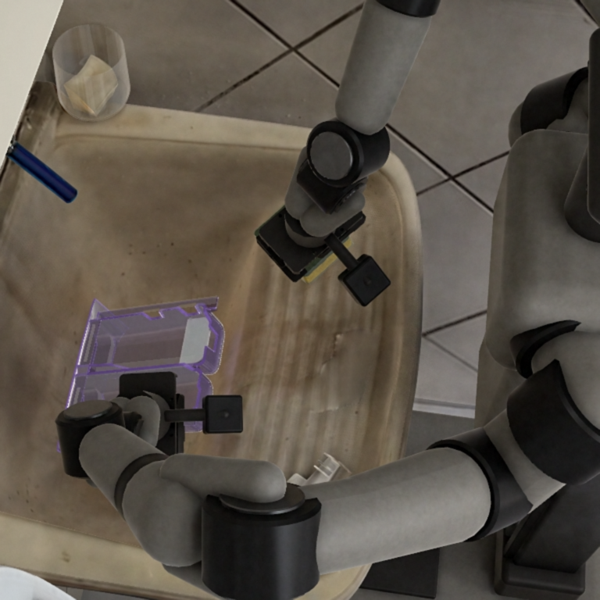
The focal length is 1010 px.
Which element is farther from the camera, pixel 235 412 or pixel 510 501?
pixel 235 412

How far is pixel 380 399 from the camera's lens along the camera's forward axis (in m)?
1.132

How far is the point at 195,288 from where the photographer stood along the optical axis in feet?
4.802

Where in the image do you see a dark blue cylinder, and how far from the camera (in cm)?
[16, 148], 91.5 cm

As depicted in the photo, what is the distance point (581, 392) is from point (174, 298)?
2.607ft

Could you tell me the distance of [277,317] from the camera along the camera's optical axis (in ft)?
4.088

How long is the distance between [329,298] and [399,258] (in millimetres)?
98

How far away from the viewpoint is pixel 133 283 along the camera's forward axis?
1.462 metres

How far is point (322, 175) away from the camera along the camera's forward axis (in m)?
0.962

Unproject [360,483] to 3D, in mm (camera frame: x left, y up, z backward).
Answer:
(-46, -141, -776)

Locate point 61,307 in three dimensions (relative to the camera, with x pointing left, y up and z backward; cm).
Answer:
(31.6, -1.0, -134.1)

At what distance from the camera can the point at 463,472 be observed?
0.818 metres

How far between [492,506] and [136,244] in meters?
0.740

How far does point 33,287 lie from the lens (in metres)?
1.262

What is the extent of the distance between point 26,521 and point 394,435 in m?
0.391

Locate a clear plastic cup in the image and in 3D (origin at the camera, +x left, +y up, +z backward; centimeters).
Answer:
[106,84], at (23.4, 26.0, -122.7)

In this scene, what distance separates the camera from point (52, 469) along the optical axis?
4.364 ft

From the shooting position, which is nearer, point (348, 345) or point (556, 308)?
point (556, 308)

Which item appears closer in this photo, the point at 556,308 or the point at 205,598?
the point at 556,308
